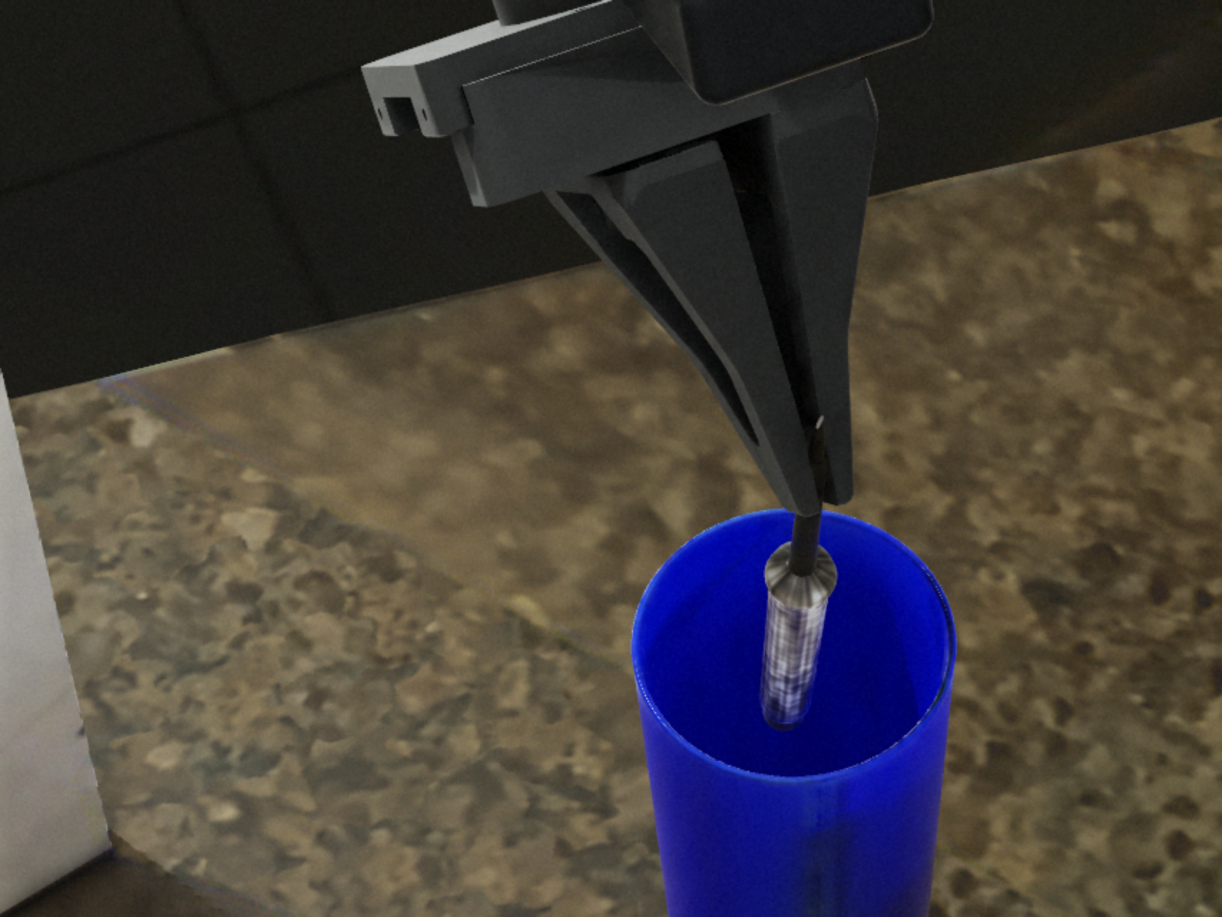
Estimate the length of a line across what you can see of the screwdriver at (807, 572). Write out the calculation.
Physical size: about 1.4 cm
Edges: (765, 571), (836, 574)
Size in the image = sqrt((836 - 765)^2 + (574 - 571)^2) = 71 px
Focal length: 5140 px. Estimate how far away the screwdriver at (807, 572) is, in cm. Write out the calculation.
Distance from the camera = focal length * physical size / size in the image = 5140 * 1.4 / 71 = 101.4 cm
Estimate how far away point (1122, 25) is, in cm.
246.3
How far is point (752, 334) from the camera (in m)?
0.91
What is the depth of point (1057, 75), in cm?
244.7
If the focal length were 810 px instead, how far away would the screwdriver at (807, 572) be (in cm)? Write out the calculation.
Distance from the camera = focal length * physical size / size in the image = 810 * 1.4 / 71 = 16.0 cm
